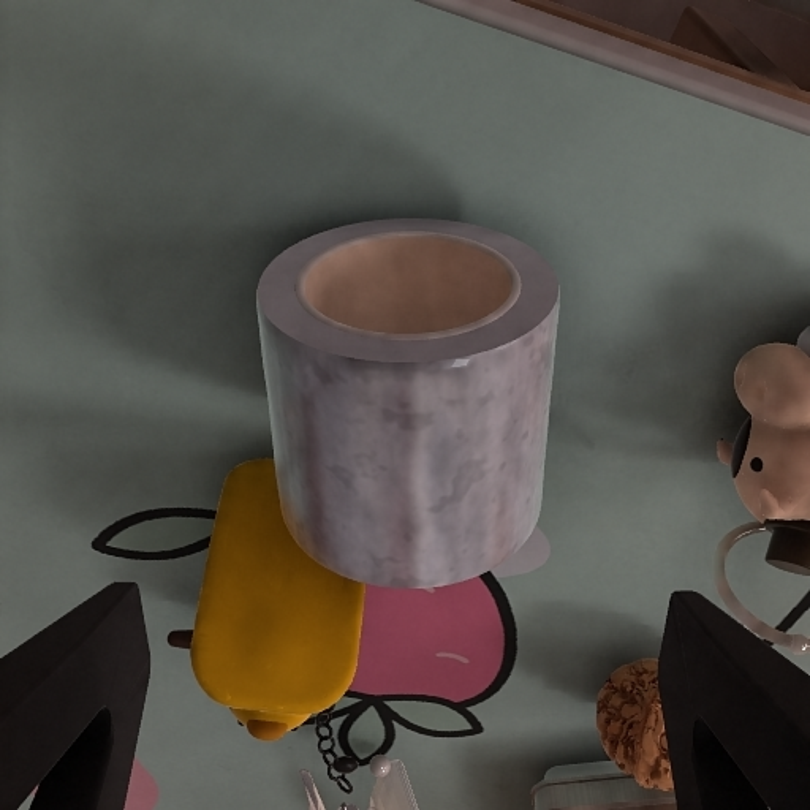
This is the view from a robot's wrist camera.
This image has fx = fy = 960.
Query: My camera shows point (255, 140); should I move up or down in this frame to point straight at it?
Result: Up.
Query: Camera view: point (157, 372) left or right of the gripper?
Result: Left.
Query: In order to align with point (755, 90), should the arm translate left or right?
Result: Right.
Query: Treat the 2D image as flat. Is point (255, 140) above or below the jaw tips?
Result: Above.
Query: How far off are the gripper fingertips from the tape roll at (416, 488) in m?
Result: 0.026m.
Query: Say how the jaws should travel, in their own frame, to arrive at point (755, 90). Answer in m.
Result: 0.056m right; 0.049m up; 0.072m forward.
